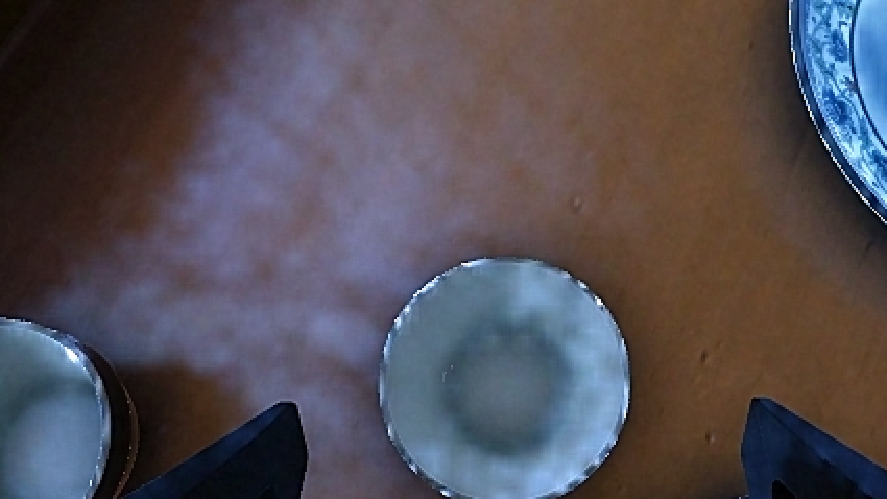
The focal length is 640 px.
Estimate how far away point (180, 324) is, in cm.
18.8
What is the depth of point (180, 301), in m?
0.190
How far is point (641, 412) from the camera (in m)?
0.186
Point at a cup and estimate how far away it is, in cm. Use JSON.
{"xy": [499, 426], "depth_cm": 17.9}
